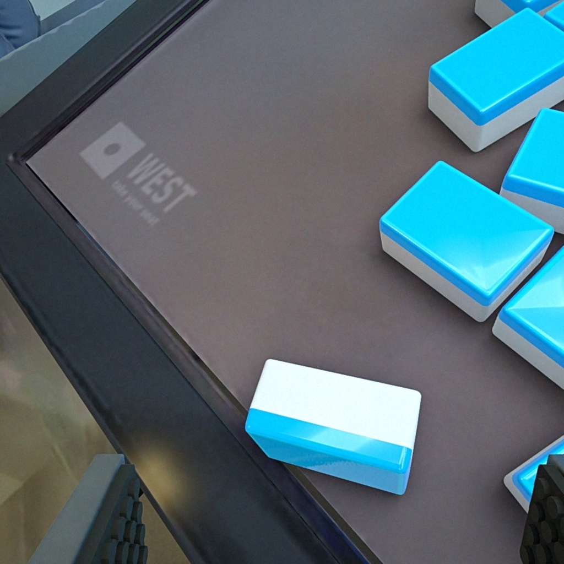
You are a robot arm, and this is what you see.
**how far ahead of the gripper tips is pixel <505, 81> along its axis**
About 5.6 inches.

**left or right to line up w/ pixel <505, 81>?**
Right.

**How close are the fingertips to pixel <528, 248>, distance-wise?**
About 4.7 inches.

**Teleop check — nudging the hand 1 inch forward, would it still be short of pixel <279, 422>? Return a boolean.**
True

**Need the left-right offset of pixel <279, 422> wrt the fingertips.**
Left 0.4 inches.

**vertical distance from gripper axis to pixel <505, 81> (gripper frame)?**
Up 3.0 inches.

